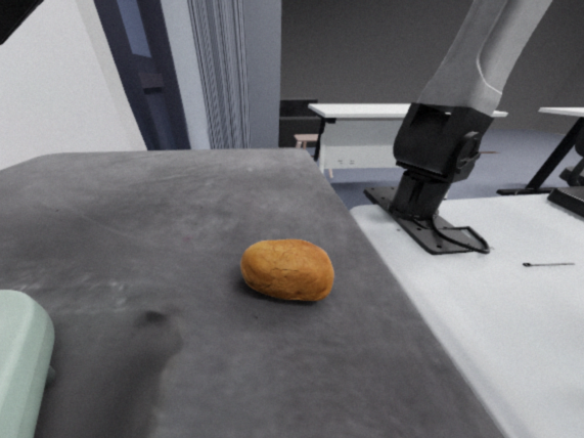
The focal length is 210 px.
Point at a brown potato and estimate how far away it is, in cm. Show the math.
Position in the image: (266, 272)
Endpoints: (241, 270), (333, 270)
Size in pixels = 333 - 241 = 92 px
True size: about 8.8 cm
Distance from the camera = focal length * true size / size in pixels = 210 * 8.8 / 92 = 20.1 cm
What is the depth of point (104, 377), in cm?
16.0
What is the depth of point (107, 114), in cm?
93.2
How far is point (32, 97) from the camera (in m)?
0.614
